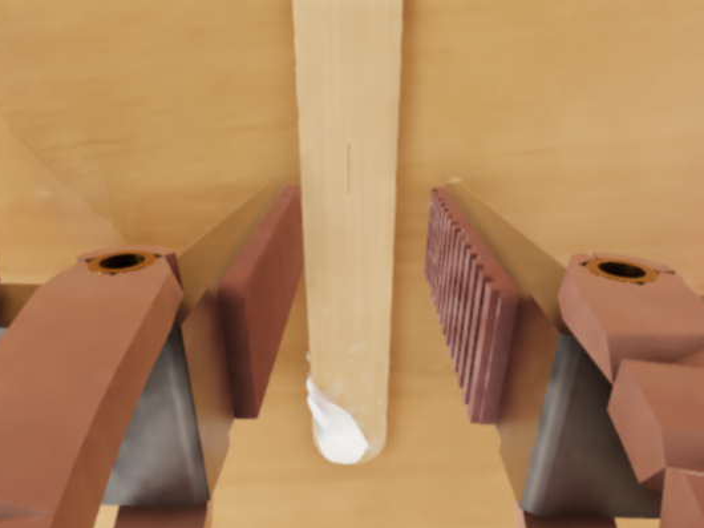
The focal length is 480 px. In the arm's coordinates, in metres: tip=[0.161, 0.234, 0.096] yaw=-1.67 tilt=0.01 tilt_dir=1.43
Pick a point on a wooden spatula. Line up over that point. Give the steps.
Wooden spatula: pixel (338, 89)
Where the gripper would land: (364, 201)
Gap right in the image ≈ -0.007 m
Gap up in the image ≈ 0.027 m
Image right, in the arm's axes = (cos(yaw), sin(yaw)) = (cos(-1.67), sin(-1.67)) = (-0.099, -0.995)
Image up, in the arm's axes = (-sin(yaw), cos(yaw)) = (0.995, -0.099)
Move = gap right × image right + gap up × image up = -0.007 × (-0.099, -0.995) + 0.027 × (0.995, -0.099) = (0.028, 0.004) m
New position = tip + move = (0.161, 0.234) + (0.028, 0.004) = (0.189, 0.238) m
Length of the move = √(0.028² + 0.004²) = 0.028 m
Lined up before the move (within 0.02 m)? 0.028 ≥ 0.02, so no
